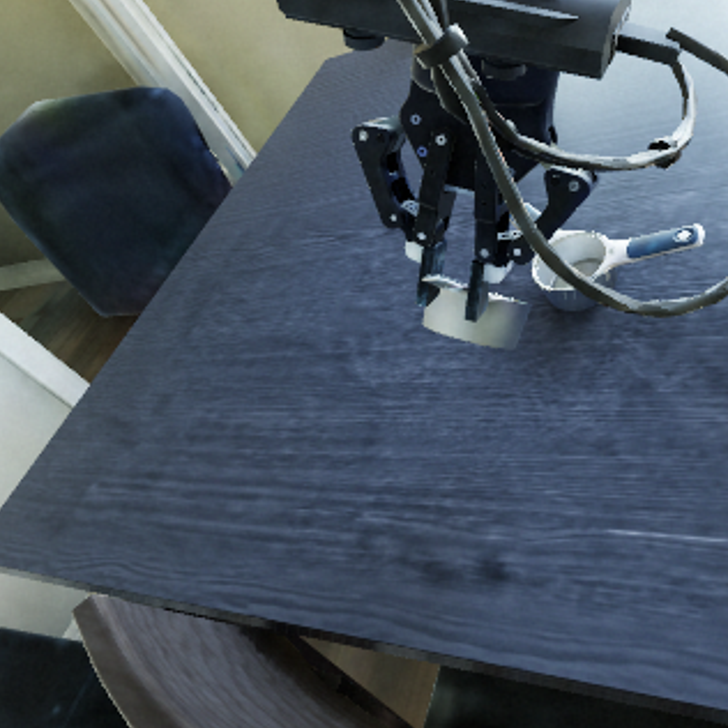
[request] Let me know whether the smallest metal measuring cup seen at (685, 238) is farther from the camera than 20 centimetres. Reply YES or NO.
[reply] YES
[request] pixel (91, 443) further than 40 centimetres from cam
Reply YES or NO.
[reply] YES
[request] depth of pixel (630, 277)
Give it in centimetres. Round it.
[reply] Roughly 53 centimetres.
[request] Who's closer to the camera, pixel (1, 445) or pixel (171, 694)?
[reply] Pixel (171, 694) is closest.
[request] In terms of distance from the camera, does pixel (153, 480) exceed pixel (519, 42)? Reply YES or NO.
[reply] YES
